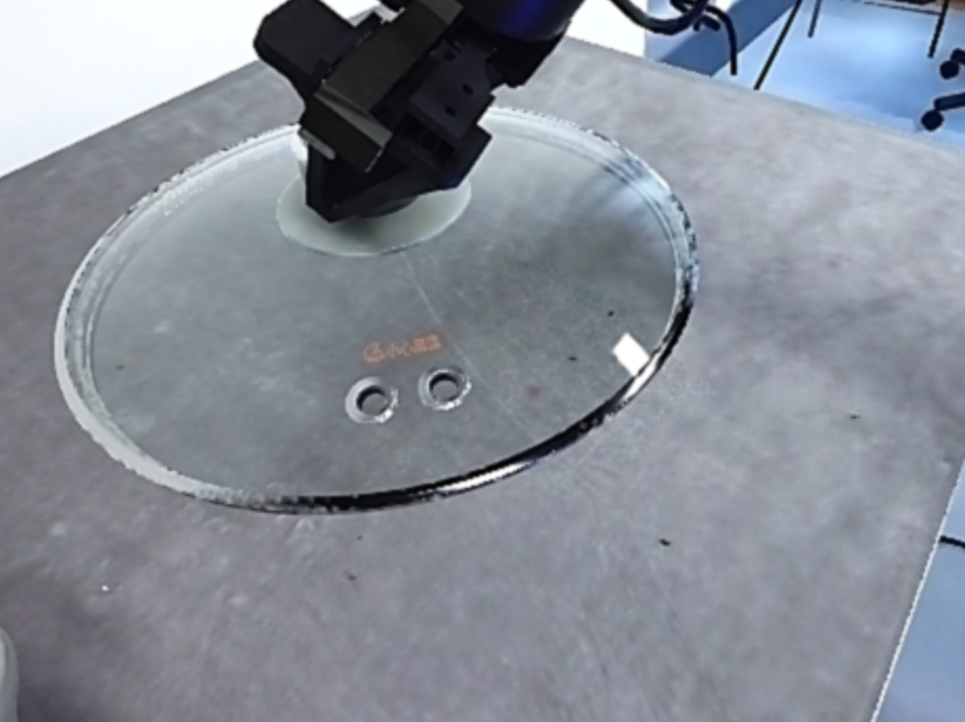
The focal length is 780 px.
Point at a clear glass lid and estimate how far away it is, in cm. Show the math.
Position in the image: (555, 281)
Edges: (54, 344), (696, 284)
Size in the image = √((696 - 54)² + (344 - 284)²) = 645 px
True size ≈ 22.2 cm
Distance = focal length · true size / size in the image = 780 · 22.2 / 645 = 26.8 cm
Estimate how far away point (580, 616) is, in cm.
38.8
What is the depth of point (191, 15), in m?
0.746
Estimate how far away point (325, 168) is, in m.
0.244
